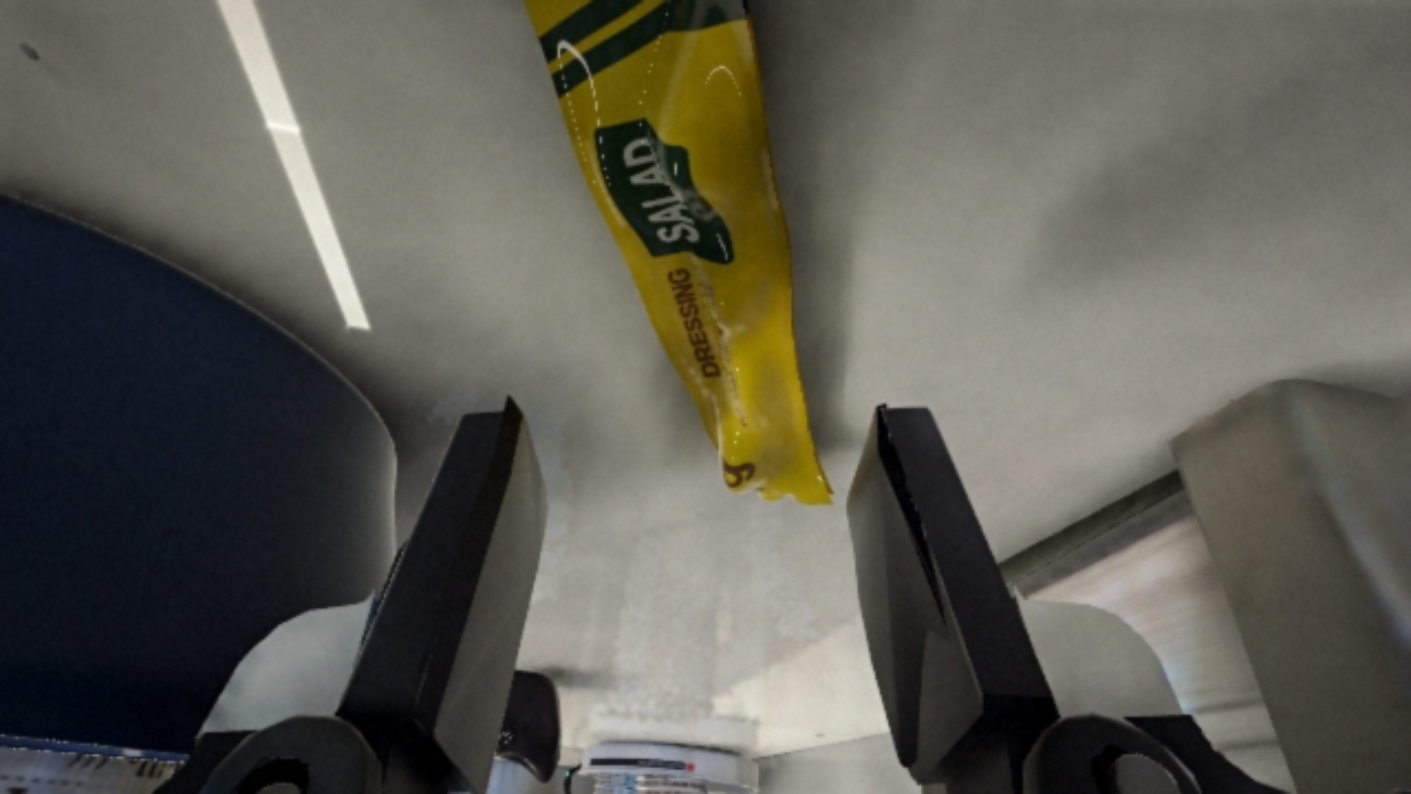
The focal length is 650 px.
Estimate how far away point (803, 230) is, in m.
0.09
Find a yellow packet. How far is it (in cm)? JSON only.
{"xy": [671, 175], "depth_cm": 7.0}
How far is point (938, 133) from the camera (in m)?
0.08
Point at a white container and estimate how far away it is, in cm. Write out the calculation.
Pixel: (669, 759)
Edge pixels: (584, 753), (758, 774)
Apparent size = sqrt((758 - 584)**2 + (774 - 753)**2) = 175 px
Real size ~ 21.4 cm
Depth = focal length * real size / apparent size = 650 * 21.4 / 175 = 79.5 cm
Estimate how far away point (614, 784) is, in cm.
80.5
